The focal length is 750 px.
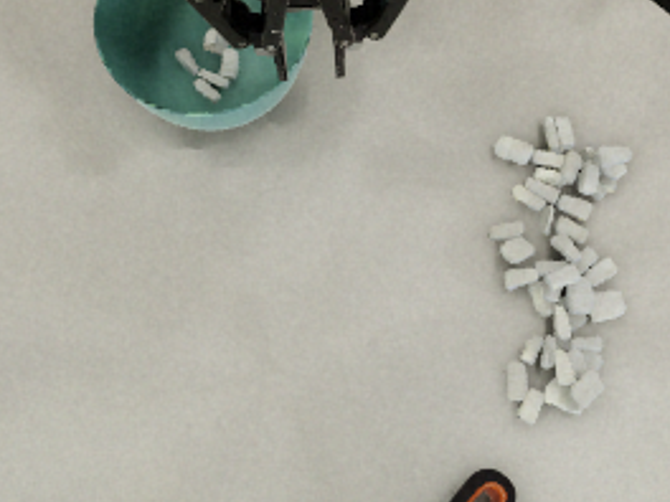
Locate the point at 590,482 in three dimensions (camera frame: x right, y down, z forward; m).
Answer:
(0.189, 0.172, 0.539)

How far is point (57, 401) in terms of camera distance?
1.858ft

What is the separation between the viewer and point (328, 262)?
59.9 centimetres

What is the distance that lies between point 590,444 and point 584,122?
0.869 feet

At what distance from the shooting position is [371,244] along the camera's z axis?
0.603 meters

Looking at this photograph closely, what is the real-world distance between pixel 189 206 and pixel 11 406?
210 mm

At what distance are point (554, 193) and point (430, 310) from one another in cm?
13.8

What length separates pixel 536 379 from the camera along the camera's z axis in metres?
0.565

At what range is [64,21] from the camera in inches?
26.60

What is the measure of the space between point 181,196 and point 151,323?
0.109m

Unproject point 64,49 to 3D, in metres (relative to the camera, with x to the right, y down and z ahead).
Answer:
(-0.235, -0.173, 0.667)

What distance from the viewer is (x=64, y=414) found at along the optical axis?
56.3cm

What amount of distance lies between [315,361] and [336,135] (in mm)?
192

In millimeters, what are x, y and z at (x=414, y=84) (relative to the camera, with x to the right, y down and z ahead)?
(67, -138, 648)

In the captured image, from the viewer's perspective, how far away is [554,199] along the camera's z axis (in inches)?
23.79

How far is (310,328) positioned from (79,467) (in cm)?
20.4

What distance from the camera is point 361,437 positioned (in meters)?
0.553

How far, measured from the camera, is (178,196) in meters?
0.620
